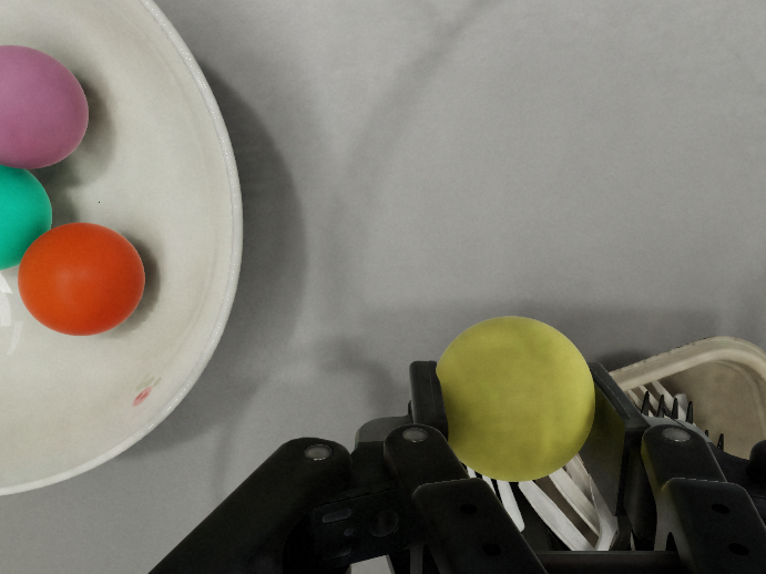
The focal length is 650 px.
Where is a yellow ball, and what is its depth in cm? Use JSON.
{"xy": [502, 400], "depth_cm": 14.1}
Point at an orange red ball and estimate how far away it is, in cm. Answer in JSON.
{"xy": [100, 267], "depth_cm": 21.3}
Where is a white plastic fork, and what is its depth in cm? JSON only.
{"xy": [541, 506], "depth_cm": 28.0}
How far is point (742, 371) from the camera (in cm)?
24.3
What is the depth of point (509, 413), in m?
0.141
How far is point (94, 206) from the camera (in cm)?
24.6
